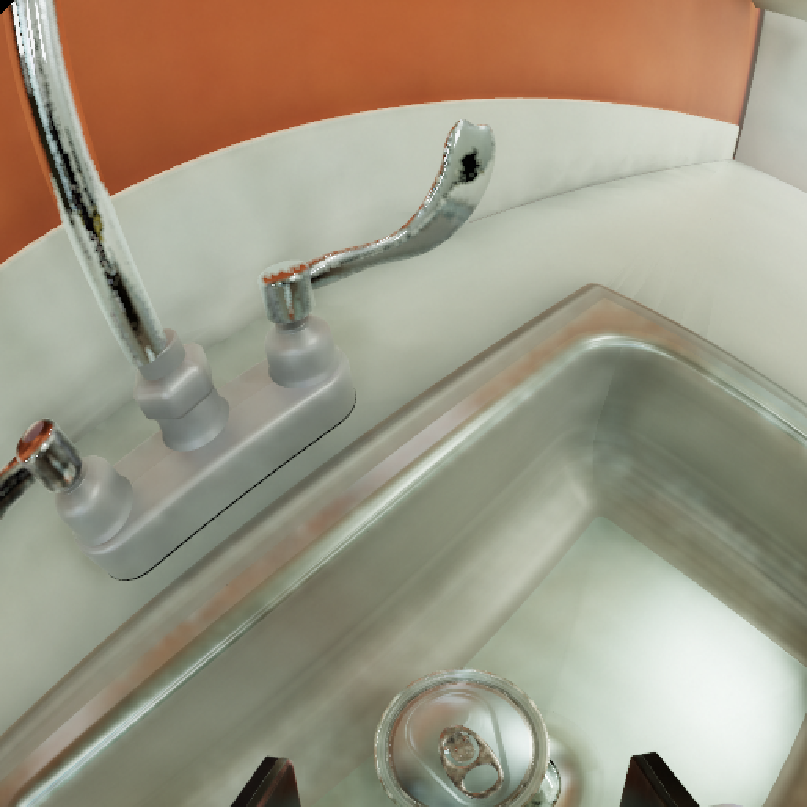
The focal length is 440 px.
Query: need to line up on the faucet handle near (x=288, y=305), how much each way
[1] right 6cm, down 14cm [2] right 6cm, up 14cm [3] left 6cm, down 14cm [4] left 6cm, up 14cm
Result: 4
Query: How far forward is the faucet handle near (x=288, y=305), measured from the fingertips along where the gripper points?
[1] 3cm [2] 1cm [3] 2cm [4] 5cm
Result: 1
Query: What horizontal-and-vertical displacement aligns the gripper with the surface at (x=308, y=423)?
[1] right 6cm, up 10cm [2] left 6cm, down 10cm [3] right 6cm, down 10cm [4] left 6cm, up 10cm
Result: 4
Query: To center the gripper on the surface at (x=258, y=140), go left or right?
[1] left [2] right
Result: 1
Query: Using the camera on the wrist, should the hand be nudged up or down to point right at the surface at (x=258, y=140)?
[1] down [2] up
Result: 2
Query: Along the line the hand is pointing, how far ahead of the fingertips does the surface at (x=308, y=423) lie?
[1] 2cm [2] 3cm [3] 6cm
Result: 3
